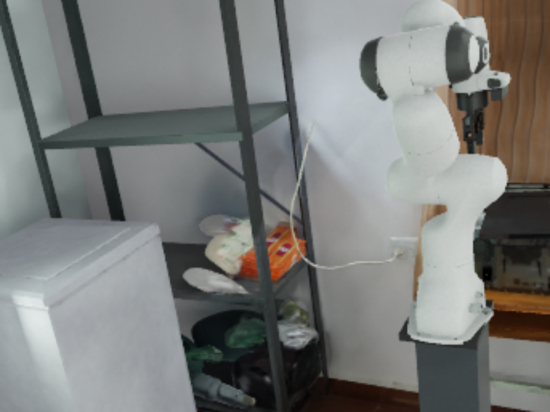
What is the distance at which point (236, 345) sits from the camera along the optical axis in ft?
8.451

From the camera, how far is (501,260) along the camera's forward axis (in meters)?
1.969

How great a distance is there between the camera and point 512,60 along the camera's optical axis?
2.178m

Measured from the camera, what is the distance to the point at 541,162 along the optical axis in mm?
2245

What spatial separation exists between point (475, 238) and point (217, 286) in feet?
2.880

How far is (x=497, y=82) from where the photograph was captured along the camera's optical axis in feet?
5.834

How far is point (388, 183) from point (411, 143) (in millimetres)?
222

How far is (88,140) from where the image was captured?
94.45 inches

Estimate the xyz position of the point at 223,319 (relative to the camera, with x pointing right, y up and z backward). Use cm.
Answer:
(-21.8, -47.9, -282.6)

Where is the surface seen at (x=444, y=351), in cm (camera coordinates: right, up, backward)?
(39.7, -35.1, -167.6)

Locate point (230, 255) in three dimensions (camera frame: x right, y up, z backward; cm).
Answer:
(-17.1, -18.8, -251.9)

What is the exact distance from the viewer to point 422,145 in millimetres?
1399

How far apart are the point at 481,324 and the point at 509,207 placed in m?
0.586

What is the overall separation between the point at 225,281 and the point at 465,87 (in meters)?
1.054

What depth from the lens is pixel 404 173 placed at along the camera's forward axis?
5.090 ft

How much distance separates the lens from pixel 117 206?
2991 mm
